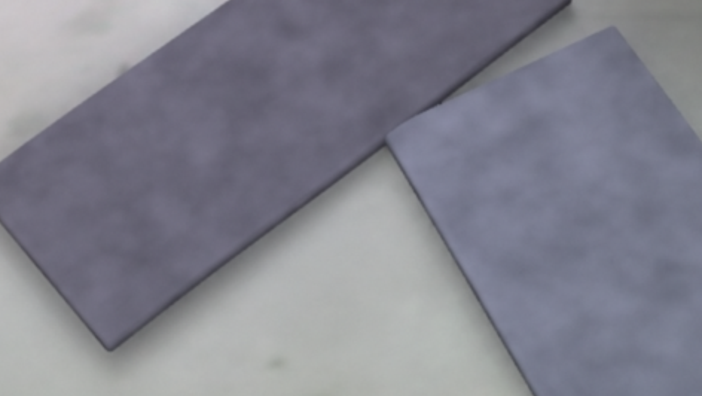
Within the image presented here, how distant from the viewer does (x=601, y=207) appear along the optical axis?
0.926 feet

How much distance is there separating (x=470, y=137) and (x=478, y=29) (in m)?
0.024

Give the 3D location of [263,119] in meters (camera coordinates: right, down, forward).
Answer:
(-0.016, -0.014, 0.303)

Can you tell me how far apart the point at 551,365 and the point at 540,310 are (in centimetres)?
1.0

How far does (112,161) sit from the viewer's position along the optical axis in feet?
0.991

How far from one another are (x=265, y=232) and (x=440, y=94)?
4.1cm

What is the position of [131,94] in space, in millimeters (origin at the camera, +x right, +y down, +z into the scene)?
(-41, -19, 310)

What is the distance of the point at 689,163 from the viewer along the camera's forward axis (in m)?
0.284

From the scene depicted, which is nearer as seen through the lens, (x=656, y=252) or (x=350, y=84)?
(x=656, y=252)

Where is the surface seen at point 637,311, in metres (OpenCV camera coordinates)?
(0.046, 0.018, 0.271)

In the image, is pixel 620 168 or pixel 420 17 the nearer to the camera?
pixel 620 168

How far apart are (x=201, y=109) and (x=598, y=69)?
2.84 inches

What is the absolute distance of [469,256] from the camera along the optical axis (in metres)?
0.281

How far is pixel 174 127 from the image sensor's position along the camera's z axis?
1.000 ft

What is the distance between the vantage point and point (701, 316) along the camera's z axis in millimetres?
269

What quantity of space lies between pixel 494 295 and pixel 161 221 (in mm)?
61

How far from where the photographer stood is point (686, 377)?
264 millimetres

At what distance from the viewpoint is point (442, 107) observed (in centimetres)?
29.9

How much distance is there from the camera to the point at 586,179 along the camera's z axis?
28.6 centimetres
